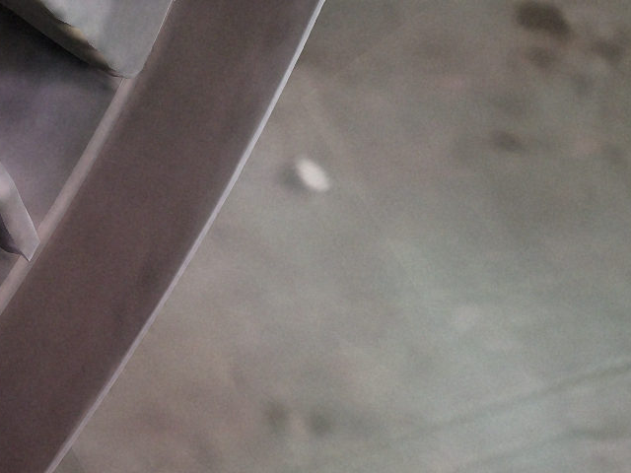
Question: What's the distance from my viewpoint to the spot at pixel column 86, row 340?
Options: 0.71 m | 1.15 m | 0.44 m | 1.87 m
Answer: 0.71 m

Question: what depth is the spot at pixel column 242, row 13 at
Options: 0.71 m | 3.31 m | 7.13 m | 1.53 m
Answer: 0.71 m

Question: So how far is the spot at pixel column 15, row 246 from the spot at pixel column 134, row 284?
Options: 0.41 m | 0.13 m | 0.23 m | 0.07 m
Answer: 0.07 m

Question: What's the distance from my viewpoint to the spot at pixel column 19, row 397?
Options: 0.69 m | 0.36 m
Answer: 0.69 m

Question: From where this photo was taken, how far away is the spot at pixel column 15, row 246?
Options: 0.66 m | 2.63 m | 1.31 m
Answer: 0.66 m

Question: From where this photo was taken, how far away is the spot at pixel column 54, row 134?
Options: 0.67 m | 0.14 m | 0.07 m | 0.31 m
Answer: 0.67 m

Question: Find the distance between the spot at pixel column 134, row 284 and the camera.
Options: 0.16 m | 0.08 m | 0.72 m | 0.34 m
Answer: 0.72 m

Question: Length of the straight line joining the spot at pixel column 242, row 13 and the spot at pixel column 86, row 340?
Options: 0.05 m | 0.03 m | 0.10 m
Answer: 0.10 m

